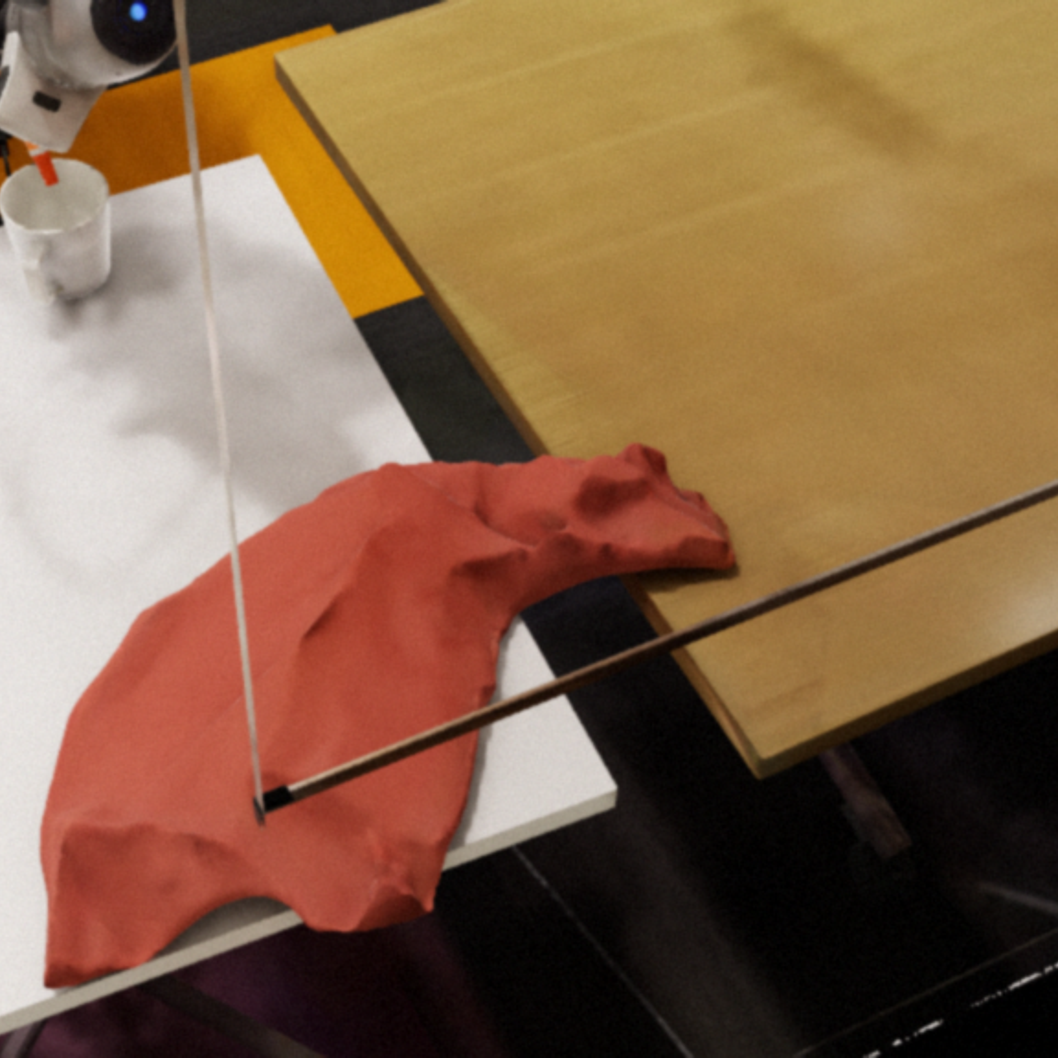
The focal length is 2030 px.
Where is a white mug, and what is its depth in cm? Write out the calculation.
Location: (76, 232)
Edges: (11, 238), (108, 221)
Size in pixels = √((108 − 11)² + (238 − 221)²) = 98 px
True size ≈ 8.4 cm
Depth = focal length × true size ÷ size in pixels = 2030 × 8.4 ÷ 98 = 174.0 cm
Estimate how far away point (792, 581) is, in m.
1.59
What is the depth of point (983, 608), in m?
1.57
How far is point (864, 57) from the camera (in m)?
2.00
